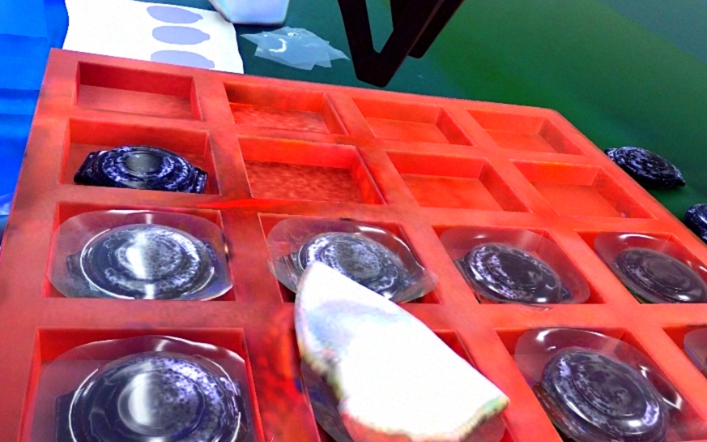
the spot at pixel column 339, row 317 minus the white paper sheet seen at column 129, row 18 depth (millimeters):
-283
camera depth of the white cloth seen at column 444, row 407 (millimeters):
214
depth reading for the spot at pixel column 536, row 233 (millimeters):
337
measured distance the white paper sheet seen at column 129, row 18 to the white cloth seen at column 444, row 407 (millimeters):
419
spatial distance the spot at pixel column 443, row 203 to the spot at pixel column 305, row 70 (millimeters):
201
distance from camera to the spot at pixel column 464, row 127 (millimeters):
425
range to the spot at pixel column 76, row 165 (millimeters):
317
